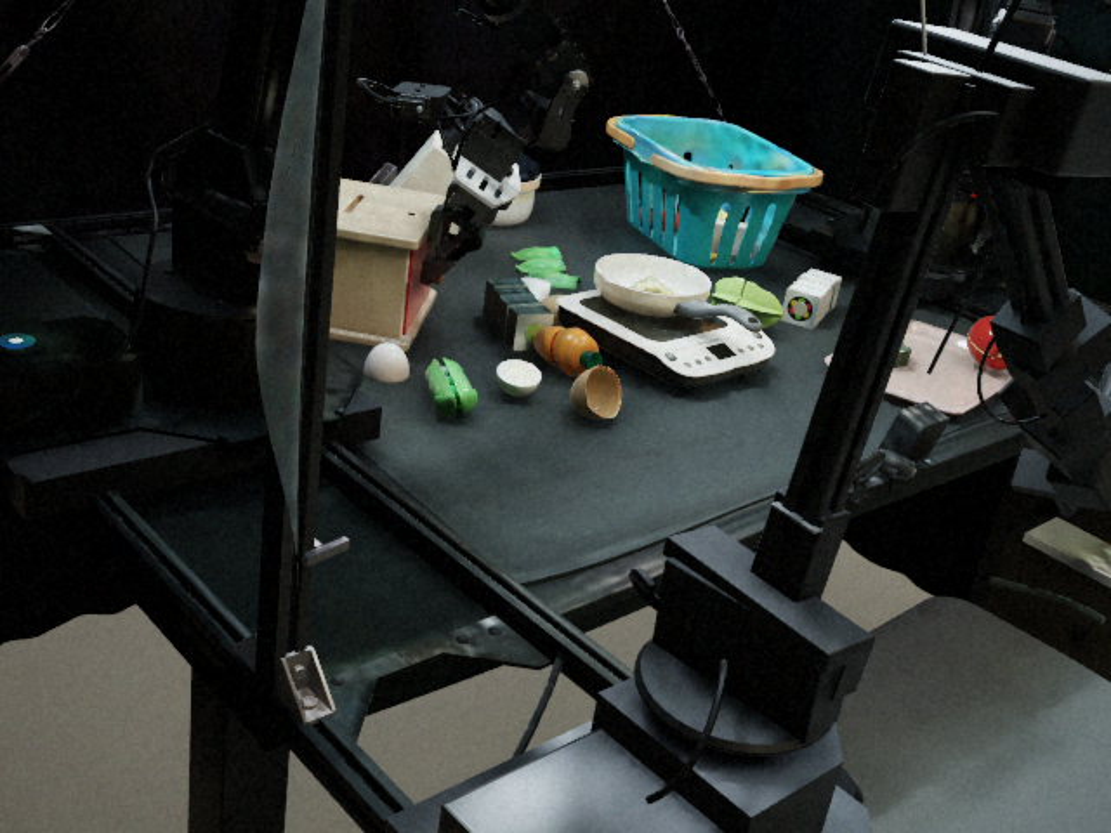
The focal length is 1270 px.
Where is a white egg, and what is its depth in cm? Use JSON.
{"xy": [377, 365], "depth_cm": 110.0}
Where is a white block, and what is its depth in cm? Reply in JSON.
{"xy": [795, 308], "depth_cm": 137.5}
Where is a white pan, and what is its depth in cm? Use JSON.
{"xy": [618, 273], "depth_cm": 130.6}
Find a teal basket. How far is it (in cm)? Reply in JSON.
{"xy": [766, 195], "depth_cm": 146.2}
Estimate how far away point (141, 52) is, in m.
1.29
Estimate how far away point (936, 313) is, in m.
1.49
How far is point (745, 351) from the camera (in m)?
1.22
